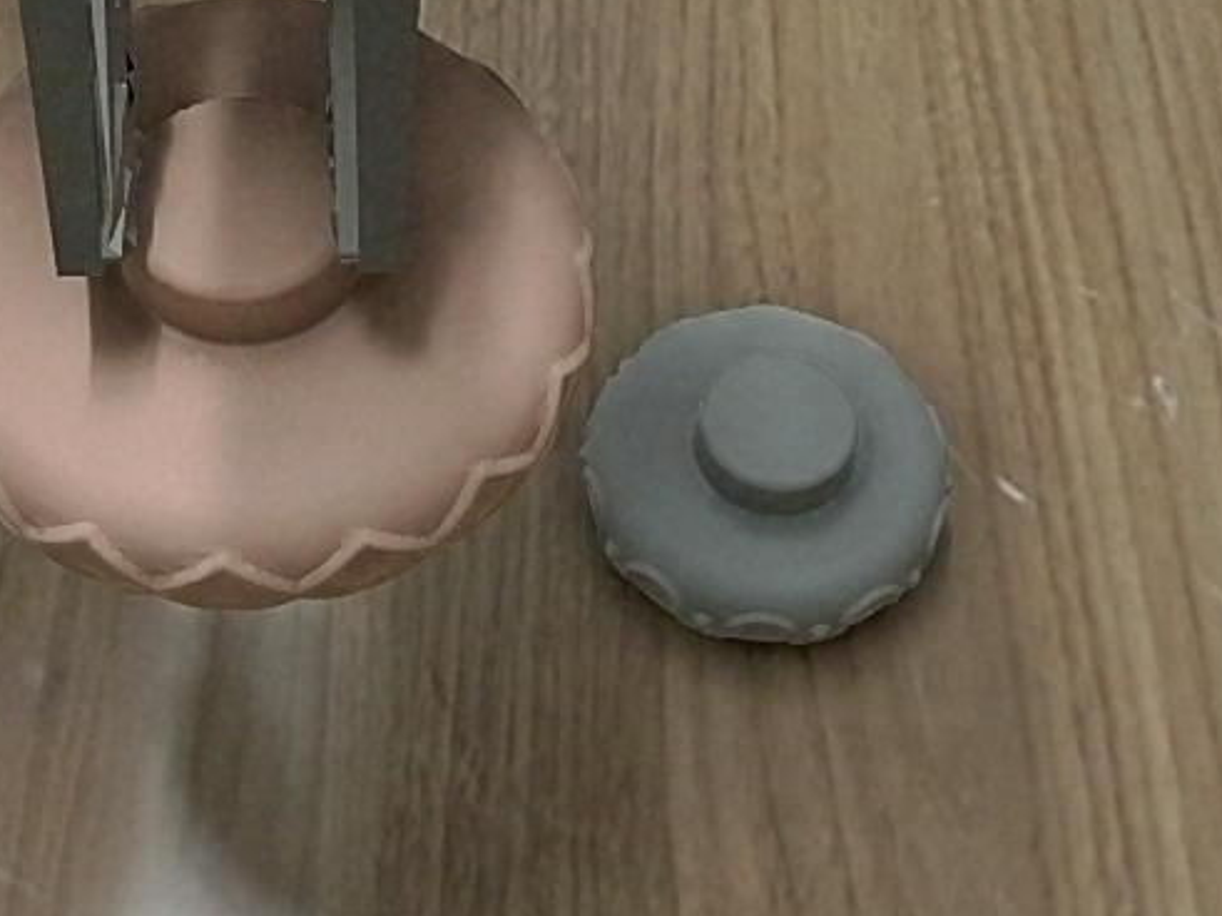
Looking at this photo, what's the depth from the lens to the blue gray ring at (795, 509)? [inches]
Somewhere near 13.3 in.
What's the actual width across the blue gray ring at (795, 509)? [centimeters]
Around 6.0 cm across.
